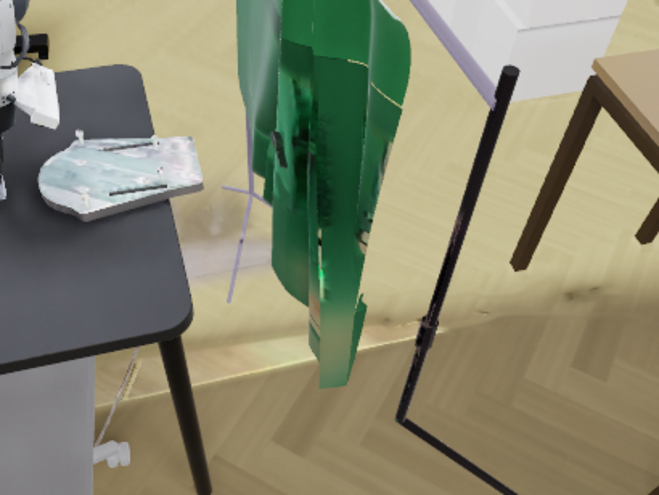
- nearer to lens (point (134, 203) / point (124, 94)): point (134, 203)
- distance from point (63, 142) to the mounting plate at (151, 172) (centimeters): 20.7
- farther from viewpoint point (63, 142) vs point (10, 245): point (63, 142)
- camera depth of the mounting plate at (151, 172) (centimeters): 120.7
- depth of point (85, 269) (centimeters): 108.5
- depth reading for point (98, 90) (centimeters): 137.9
